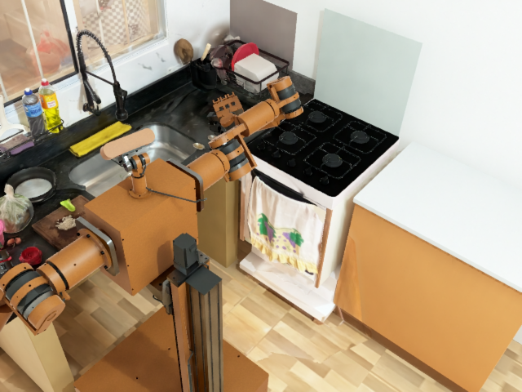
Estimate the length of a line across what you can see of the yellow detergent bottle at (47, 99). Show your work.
True span ≈ 21.0 cm
Opposite edges: (42, 78), (55, 125)
Span in pixels = sqrt((55 - 42)^2 + (125 - 78)^2) = 49 px
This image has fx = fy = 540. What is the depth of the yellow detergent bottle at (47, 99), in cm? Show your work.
Distance = focal length * true span / span in pixels = 540 * 21.0 / 49 = 231.4 cm
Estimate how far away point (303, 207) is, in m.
2.427
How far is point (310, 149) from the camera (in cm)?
254.3
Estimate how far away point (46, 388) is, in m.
2.494
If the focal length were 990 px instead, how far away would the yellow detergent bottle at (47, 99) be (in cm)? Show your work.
Distance = focal length * true span / span in pixels = 990 * 21.0 / 49 = 424.3 cm
